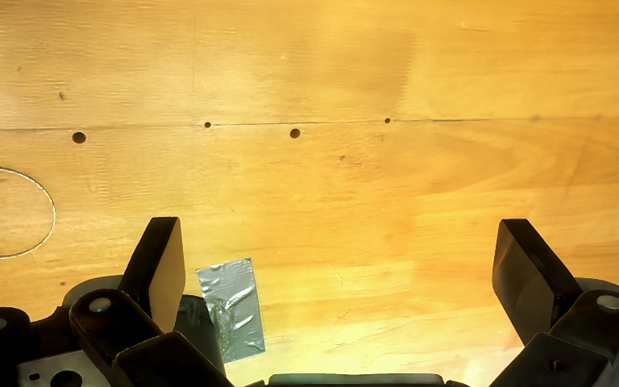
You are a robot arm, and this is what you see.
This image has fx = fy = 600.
farther one between the surface at (564, 136) and the surface at (246, 72) = The surface at (564, 136)
farther one between the surface at (485, 384) and the surface at (221, 276) = The surface at (485, 384)
the surface at (366, 255) depth = 56 centimeters
the surface at (282, 283) depth (from camera) = 55 centimeters
the surface at (266, 222) ↔ the surface at (221, 276) distance = 7 centimeters
lens-to-surface at (266, 222) distance = 51 centimeters
